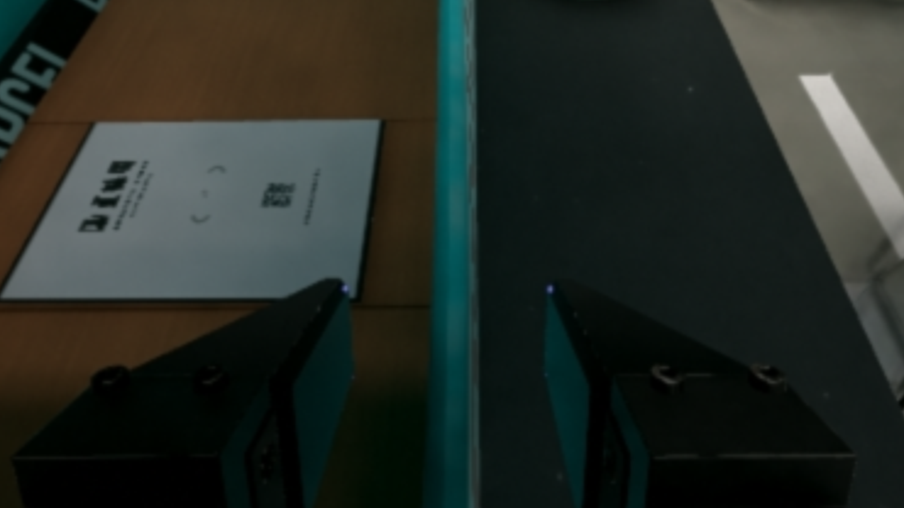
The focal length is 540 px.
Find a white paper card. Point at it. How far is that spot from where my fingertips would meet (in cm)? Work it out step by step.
Where the fingertips would meet: at (451, 330), depth ≈ 10.2 cm
White paper card: at (218, 191), depth ≈ 28.1 cm
Forward = object depth - fingertip depth = 28.1 - 10.2 = 17.9 cm
Right of the fingertips ≈ -12.6 cm
Down from the fingertips ≈ -2.6 cm
Total distance = √(forward² + right² + down²) = √(17.9² + (-12.6)² + (-2.6)²) = 22.0 cm
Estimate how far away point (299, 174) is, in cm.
28.7
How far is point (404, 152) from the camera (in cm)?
29.9
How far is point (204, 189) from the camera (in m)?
0.28
